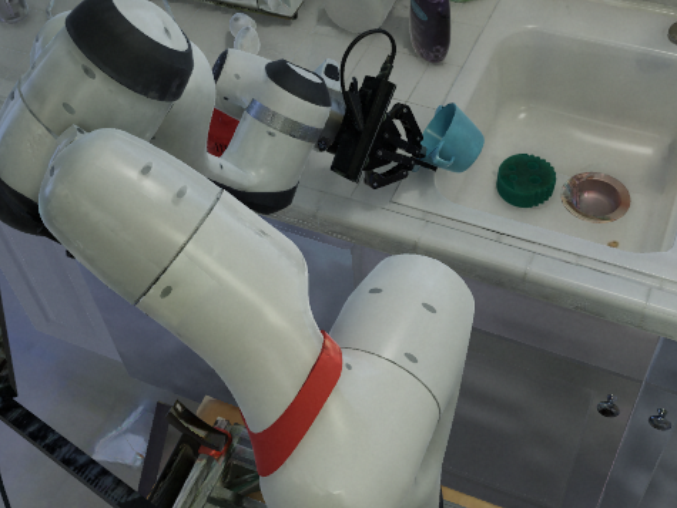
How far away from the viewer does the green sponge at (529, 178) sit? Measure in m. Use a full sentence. The range from the camera to the green sponge at (529, 178) is 1.54 m.
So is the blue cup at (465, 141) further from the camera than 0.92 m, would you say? yes
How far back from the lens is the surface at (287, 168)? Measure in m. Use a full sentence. The camera sees the surface at (287, 168) at a depth of 1.08 m.
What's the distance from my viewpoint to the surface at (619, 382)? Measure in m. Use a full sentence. The distance from the camera to the surface at (619, 382) is 1.35 m.
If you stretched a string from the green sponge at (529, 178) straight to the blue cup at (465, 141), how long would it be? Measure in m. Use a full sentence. From the green sponge at (529, 178) to the blue cup at (465, 141) it is 0.31 m.
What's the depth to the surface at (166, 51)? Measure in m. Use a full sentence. Measured from the camera, the surface at (166, 51) is 0.68 m away.
